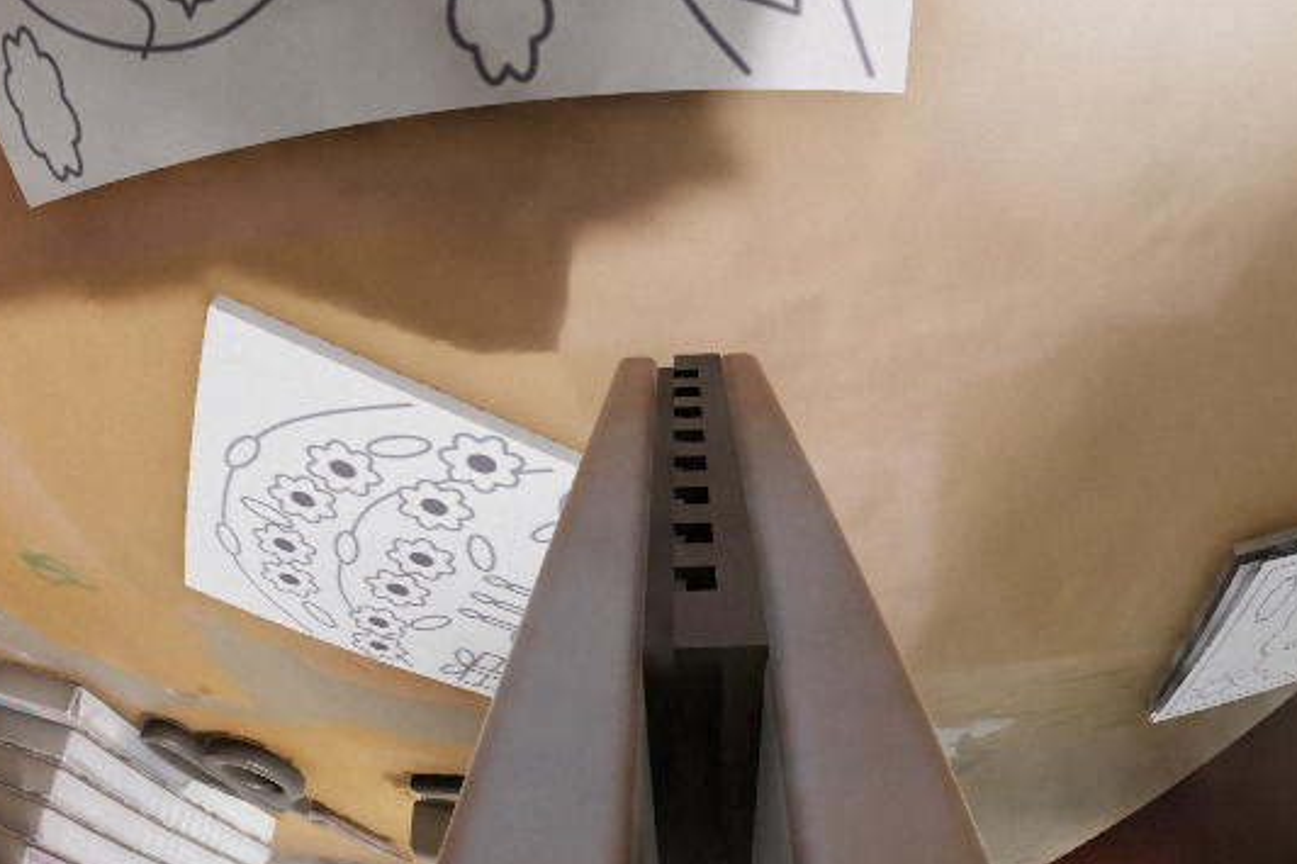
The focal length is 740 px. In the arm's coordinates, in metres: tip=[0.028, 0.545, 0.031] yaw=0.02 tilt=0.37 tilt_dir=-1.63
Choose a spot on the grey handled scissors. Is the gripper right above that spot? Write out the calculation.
Grey handled scissors: pixel (254, 777)
Spot straight below the gripper: (691, 274)
Offset right in the picture: about -0.193 m
Offset up in the picture: about -0.235 m
Picture right, in the arm's axes = (cos(yaw), sin(yaw)) = (cos(0.02), sin(0.02)) = (1.000, 0.020)
Picture up, in the arm's axes = (-sin(yaw), cos(yaw)) = (-0.020, 1.000)
Move = offset right * picture right + offset up * picture up = -0.193 * (1.000, 0.020) + (-0.235) * (-0.020, 1.000) = (-0.188, -0.239) m
Goal = tip + move = (0.028, 0.545) + (-0.188, -0.239) = (-0.160, 0.306) m
Length of the move = sqrt((-0.188)^2 + (-0.239)^2) = 0.304 m
Lined up (within 0.02 m)? 0.304 >= 0.02, so no
